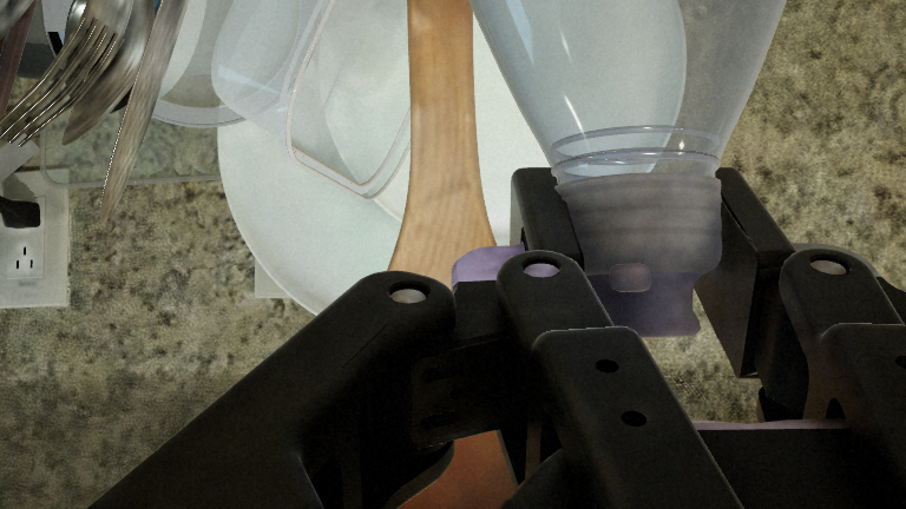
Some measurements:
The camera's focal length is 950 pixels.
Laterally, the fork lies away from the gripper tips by 0.135 m to the left.
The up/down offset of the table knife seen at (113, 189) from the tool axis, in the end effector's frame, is 0.065 m down.
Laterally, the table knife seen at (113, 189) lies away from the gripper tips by 0.153 m to the left.
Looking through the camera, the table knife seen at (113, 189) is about 0.350 m away.
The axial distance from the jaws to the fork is 0.141 m.
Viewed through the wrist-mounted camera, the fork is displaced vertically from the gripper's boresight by 0.007 m up.
